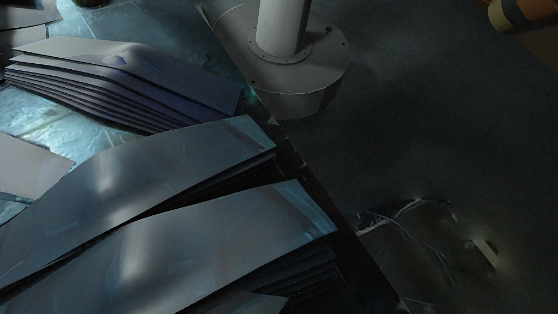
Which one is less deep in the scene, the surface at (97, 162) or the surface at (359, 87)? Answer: surface at (97, 162)
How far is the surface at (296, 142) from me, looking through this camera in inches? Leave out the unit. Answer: 52.3
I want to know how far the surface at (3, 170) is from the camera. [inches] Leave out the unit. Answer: 13.6
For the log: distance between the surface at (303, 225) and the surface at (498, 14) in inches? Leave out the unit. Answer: 11.6
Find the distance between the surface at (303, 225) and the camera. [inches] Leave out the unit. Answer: 10.3
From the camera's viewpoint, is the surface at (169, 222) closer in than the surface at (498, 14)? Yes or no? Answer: yes
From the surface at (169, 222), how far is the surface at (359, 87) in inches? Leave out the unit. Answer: 57.8
